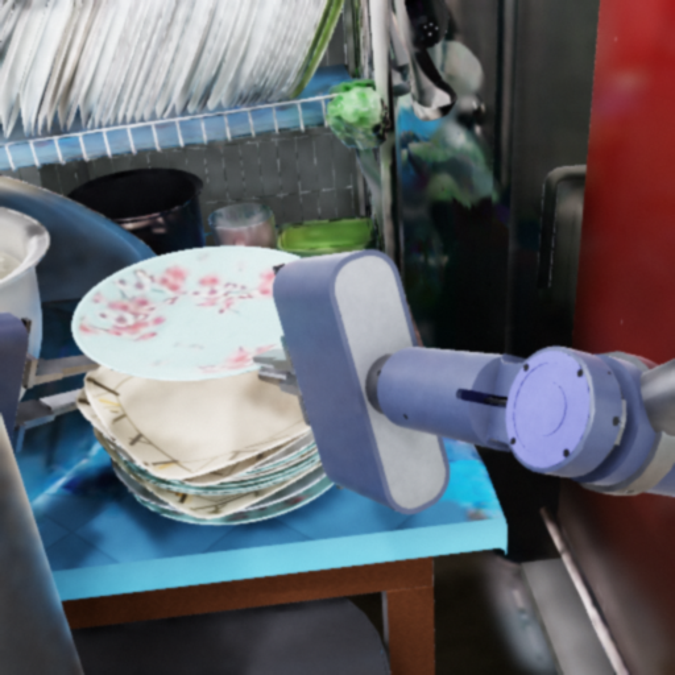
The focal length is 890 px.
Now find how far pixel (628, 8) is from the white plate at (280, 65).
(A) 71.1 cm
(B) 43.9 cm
(B)
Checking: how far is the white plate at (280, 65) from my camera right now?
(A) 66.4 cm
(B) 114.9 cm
(B)
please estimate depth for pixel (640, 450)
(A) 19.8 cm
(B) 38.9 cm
(B)
